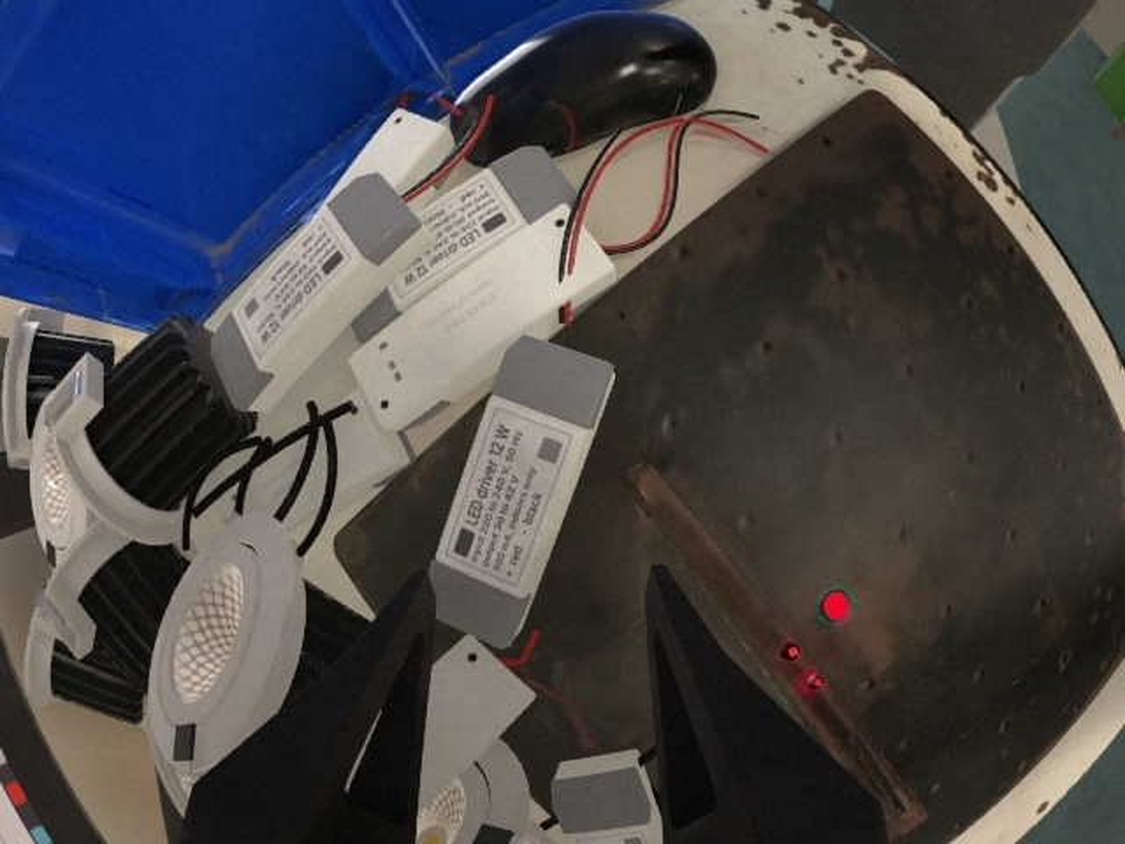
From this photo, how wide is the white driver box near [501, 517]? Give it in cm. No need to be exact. Around 3 cm, I'd say.
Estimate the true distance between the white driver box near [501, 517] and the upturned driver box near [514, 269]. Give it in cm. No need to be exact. My estimate is 8 cm.
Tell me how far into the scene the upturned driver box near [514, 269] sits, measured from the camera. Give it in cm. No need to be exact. Looks like 15 cm.
